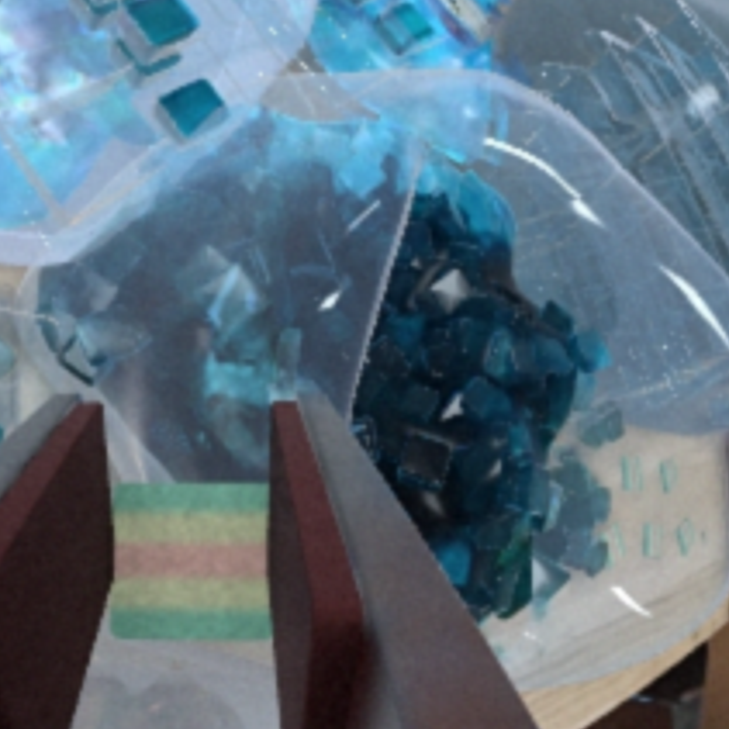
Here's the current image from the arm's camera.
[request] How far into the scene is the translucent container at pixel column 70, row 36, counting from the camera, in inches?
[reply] 6.2 inches
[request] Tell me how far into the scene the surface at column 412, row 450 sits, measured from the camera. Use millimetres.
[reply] 210 millimetres
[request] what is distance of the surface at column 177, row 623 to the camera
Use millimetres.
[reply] 69 millimetres
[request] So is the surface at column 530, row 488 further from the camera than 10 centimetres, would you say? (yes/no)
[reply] yes
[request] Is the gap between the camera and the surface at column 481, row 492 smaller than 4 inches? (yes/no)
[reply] no
